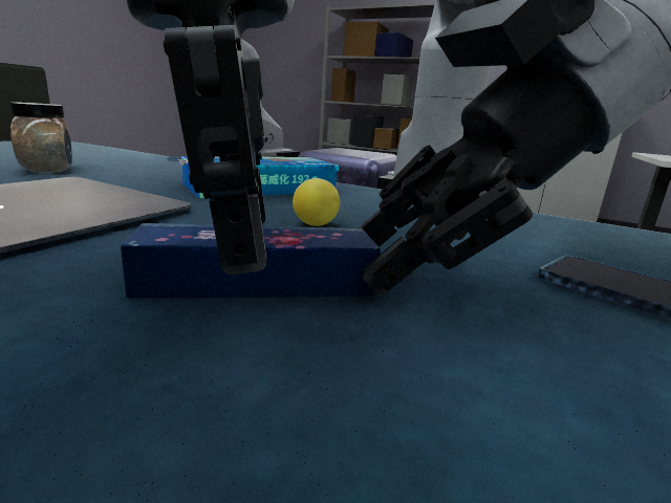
(1) What's the distance from my viewpoint to the smartphone at (x=613, y=285)? Roughly is fine.
Solution: 31 centimeters
(2) How much distance separates the camera from the yellow ball at (x=314, y=209)? Roughly is fine.
Solution: 41 centimeters
(3) Find the distance between the jar at (x=37, y=153) and the camera. Roughly is fine.
Solution: 59 centimeters
(4) Along the viewing direction, how far away is the silver laptop at (x=92, y=202)? Roughly is fine.
Solution: 43 centimeters
(5) Nearer to camera: the point at (x=412, y=443), or the point at (x=454, y=212)?
Solution: the point at (x=412, y=443)
(6) If you stretched a string from the yellow ball at (x=314, y=209) straight to the silver laptop at (x=92, y=202), how long would it be? Roughly is fine.
Solution: 23 centimeters
(7) Need depth of the point at (x=128, y=409) from the camera. Roughly is fine.
Solution: 16 centimeters
(8) Quick check: how far is the smartphone at (x=613, y=285) from the point at (x=598, y=62)? Roughly is fine.
Solution: 17 centimeters
